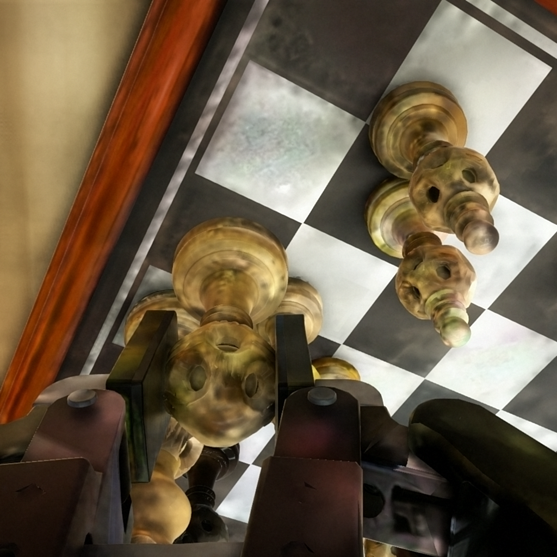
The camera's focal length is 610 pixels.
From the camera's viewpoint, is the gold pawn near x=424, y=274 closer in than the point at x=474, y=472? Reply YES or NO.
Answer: NO
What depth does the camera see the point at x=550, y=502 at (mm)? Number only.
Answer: 73
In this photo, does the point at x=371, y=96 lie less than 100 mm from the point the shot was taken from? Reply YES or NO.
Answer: NO
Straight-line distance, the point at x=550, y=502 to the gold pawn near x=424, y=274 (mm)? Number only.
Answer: 92
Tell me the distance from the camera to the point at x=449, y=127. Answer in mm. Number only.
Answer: 176
